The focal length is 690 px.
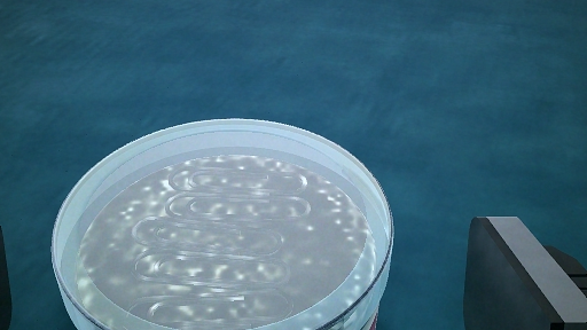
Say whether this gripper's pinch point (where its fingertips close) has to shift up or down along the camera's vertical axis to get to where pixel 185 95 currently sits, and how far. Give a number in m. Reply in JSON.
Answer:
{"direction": "up", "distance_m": 0.039}

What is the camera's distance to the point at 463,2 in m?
0.276

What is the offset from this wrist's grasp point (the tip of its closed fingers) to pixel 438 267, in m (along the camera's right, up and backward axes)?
(0.045, -0.008, -0.044)

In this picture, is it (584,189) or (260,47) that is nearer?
(584,189)

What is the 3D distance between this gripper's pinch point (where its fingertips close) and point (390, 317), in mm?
48

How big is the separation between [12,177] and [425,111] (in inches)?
4.87

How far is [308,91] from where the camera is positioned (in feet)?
0.739

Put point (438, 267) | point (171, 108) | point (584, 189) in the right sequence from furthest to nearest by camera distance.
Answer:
1. point (171, 108)
2. point (584, 189)
3. point (438, 267)

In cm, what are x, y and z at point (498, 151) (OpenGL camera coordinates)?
(6.0, 0.4, -20.1)

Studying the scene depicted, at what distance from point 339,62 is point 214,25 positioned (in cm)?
5.3

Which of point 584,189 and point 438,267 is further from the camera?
point 584,189

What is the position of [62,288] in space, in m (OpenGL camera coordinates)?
(-0.037, -0.020, -0.111)

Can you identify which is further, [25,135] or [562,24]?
[562,24]

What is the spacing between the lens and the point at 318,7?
0.272 m

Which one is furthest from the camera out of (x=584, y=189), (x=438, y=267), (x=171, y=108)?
(x=171, y=108)

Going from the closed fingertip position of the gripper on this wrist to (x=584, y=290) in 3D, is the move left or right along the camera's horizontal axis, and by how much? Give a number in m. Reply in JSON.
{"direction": "right", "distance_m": 0.051}

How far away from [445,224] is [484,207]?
1.3 cm

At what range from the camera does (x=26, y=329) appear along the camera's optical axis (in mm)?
151

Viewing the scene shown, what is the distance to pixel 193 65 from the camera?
0.778 ft

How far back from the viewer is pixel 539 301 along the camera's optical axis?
8.5cm

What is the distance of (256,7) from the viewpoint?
0.891ft

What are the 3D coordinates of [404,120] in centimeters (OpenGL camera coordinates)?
(3.4, 1.4, -21.3)

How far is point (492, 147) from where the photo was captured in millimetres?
203

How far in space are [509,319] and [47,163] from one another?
14.3cm

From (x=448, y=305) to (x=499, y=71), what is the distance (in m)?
0.107

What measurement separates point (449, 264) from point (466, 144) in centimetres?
4.9

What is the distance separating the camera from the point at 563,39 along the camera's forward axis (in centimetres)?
25.3
